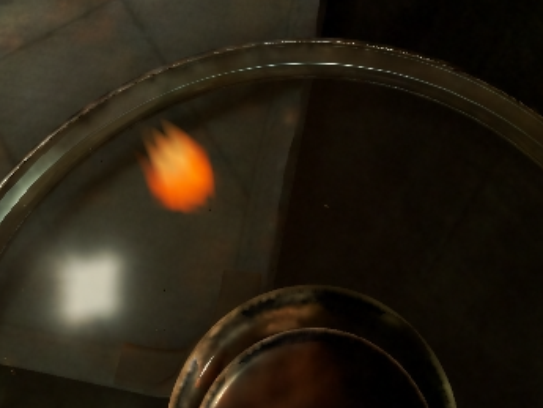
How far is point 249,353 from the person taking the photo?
0.380 feet

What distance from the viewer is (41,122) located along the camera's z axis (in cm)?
18.8

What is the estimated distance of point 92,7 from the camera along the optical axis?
0.198 metres

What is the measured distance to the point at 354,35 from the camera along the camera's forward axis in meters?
0.198

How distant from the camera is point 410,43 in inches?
7.70

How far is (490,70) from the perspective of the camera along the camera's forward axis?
7.50 inches

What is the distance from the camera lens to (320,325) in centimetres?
13.7

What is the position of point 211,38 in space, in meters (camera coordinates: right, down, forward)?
(-0.017, -0.049, 0.190)

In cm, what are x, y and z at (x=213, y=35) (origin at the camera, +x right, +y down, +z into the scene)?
(-1.7, -5.0, 19.0)

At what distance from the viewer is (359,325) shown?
0.449ft

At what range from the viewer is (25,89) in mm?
191
